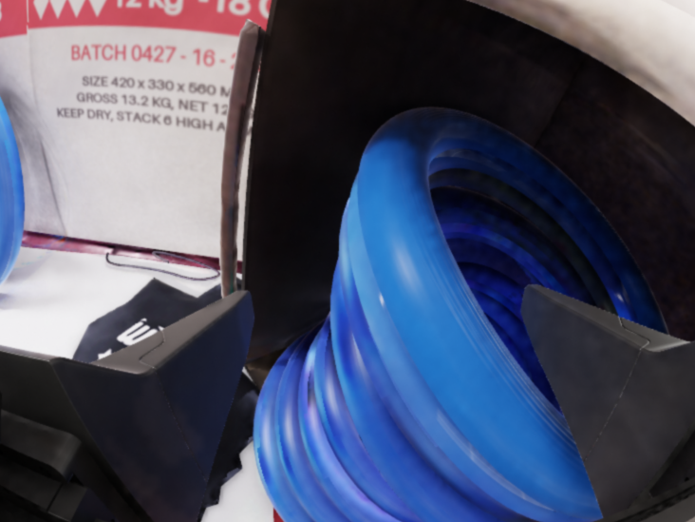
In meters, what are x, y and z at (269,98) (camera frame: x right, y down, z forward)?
(-0.038, -0.078, 0.161)

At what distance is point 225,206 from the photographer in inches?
8.46

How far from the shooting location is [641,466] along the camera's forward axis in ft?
0.166

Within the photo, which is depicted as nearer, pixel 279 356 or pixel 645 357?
pixel 645 357

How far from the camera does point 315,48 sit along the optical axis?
6.03 inches

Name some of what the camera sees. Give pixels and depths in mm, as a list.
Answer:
- dark blue ring [524, 278]: 376 mm

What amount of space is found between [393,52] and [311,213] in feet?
0.392

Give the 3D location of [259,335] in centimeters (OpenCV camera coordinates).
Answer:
(-8.4, 7.0, 33.5)

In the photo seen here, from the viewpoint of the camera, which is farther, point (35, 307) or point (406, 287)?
point (35, 307)

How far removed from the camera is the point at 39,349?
11.70 inches

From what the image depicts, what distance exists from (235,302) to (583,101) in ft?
1.397

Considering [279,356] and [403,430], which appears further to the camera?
[279,356]

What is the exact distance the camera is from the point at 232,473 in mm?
290

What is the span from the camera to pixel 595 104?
12.49 inches

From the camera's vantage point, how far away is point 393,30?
168 millimetres

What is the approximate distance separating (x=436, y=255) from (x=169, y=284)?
0.374 metres

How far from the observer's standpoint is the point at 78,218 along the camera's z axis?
37.8 cm

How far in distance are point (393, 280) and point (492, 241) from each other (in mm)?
274
